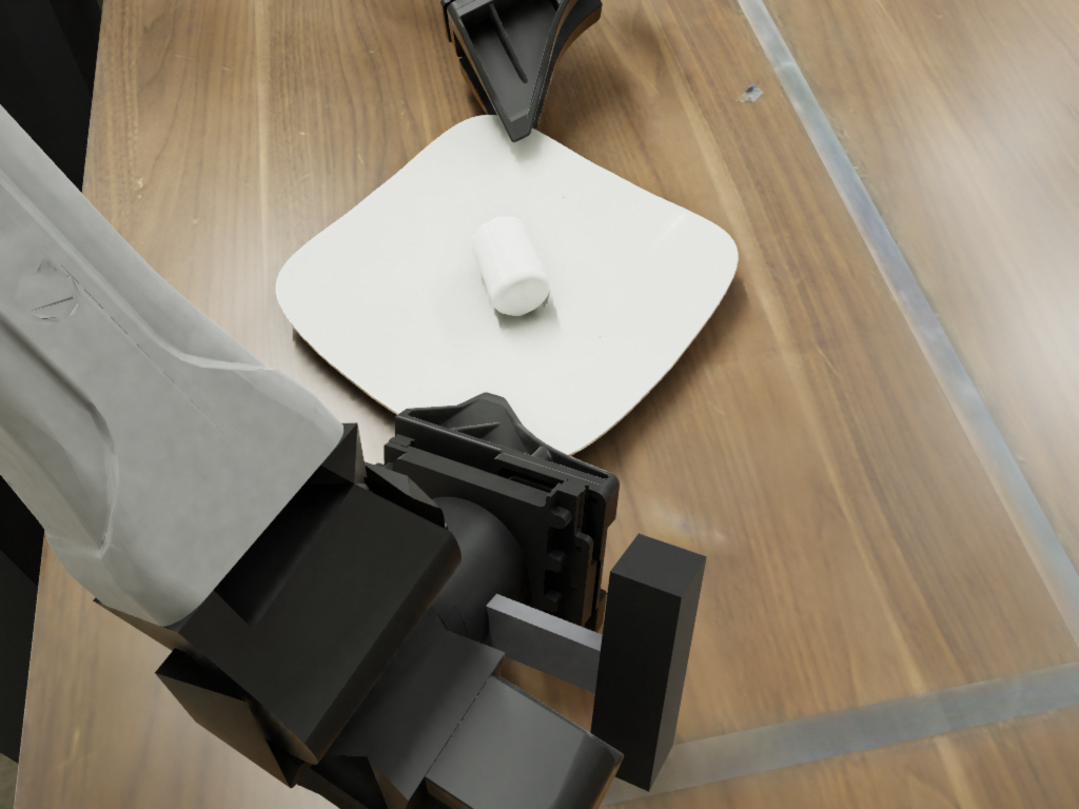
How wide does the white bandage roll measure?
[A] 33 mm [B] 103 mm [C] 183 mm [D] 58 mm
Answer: A
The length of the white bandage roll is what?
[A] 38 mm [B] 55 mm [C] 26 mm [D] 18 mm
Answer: B
